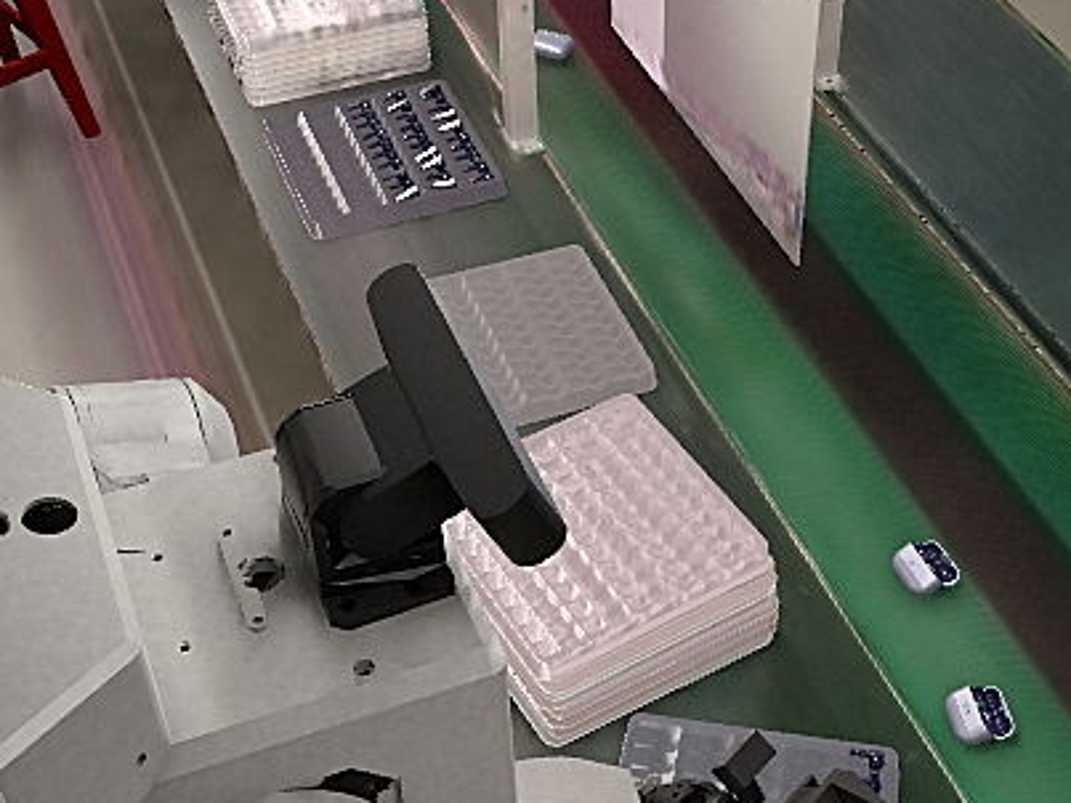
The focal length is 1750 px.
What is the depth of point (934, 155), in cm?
232.4
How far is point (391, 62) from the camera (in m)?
2.418
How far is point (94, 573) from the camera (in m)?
0.744
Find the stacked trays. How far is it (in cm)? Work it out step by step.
Position in the image: (575, 679)
Opposite edges: (546, 693), (772, 571)
Size in pixels = sqrt((772 - 546)^2 + (693 - 571)^2) = 257 px
True size ≈ 24.9 cm
Depth = focal length * true size / size in pixels = 1750 * 24.9 / 257 = 169.6 cm
